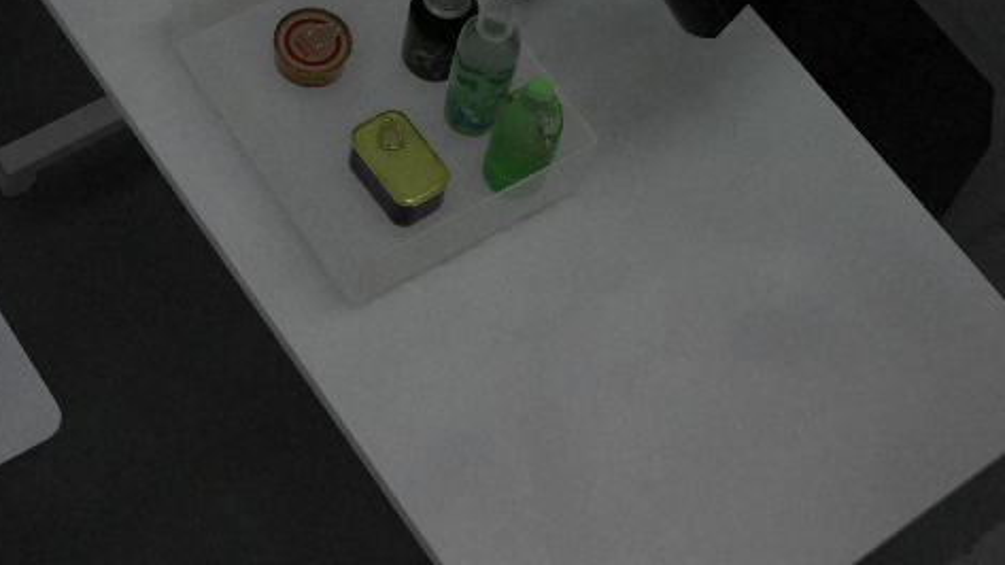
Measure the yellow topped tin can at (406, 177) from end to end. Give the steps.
Physical size ≈ 10.5 cm
Endpoints: (363, 122), (433, 212)
Apparent size = √((433 - 363)² + (212 - 122)²) = 114 px
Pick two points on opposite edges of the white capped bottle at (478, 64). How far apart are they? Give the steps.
Physical size ≈ 5.6 cm
Endpoints: (454, 57), (513, 74)
Apparent size = √((513 - 454)² + (74 - 57)²) = 61 px
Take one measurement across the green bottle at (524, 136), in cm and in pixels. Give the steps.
Physical size ≈ 6.0 cm
Endpoints: (493, 126), (556, 147)
Apparent size = √((556 - 493)² + (147 - 126)²) = 66 px
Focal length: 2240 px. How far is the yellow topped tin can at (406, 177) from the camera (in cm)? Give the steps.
Depth = focal length · physical size / apparent size = 2240 · 10.5 / 114 = 206.3 cm
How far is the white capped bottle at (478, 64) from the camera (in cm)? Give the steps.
Depth = focal length · physical size / apparent size = 2240 · 5.6 / 61 = 205.6 cm
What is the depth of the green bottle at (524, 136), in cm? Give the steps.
Depth = focal length · physical size / apparent size = 2240 · 6.0 / 66 = 203.6 cm
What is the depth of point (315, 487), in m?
2.750
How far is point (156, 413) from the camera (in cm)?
278.2
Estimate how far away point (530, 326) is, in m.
2.035
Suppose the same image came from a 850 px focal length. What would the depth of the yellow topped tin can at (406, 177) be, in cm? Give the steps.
Depth = focal length · physical size / apparent size = 850 · 10.5 / 114 = 78.3 cm
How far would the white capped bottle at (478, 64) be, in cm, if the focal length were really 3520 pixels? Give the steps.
Depth = focal length · physical size / apparent size = 3520 · 5.6 / 61 = 323.1 cm
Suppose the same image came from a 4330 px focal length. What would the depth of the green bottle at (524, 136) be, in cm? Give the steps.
Depth = focal length · physical size / apparent size = 4330 · 6.0 / 66 = 393.6 cm
